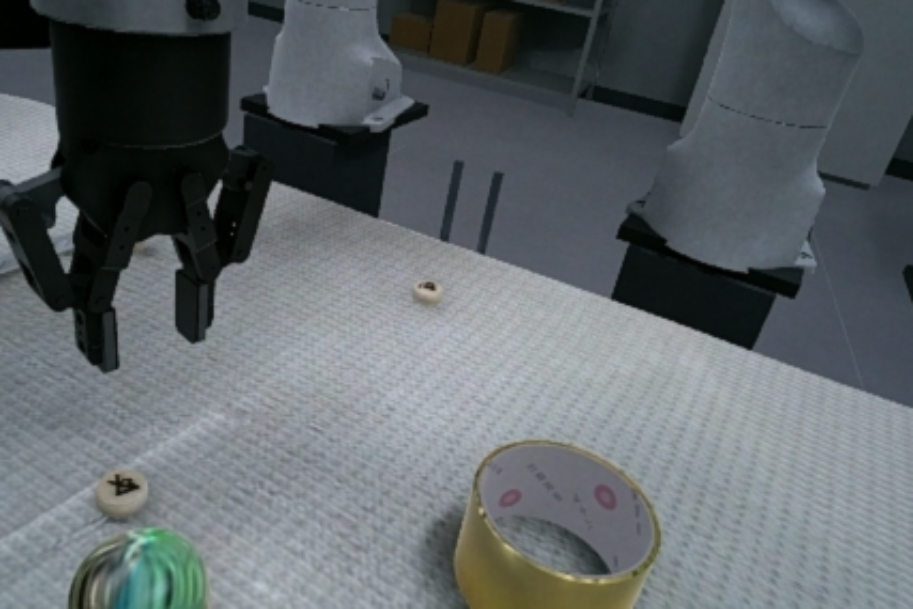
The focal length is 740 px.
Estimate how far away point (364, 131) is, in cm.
90.9
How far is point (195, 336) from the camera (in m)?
0.40
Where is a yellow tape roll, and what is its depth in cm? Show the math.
Pixel: (482, 556)
Opposite edges: (462, 524), (658, 524)
Apparent size = 658 - 462 = 196 px
Actual size ≈ 9.0 cm
Distance from the camera = focal length · actual size / apparent size = 740 · 9.0 / 196 = 34.0 cm
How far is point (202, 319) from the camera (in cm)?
39.9
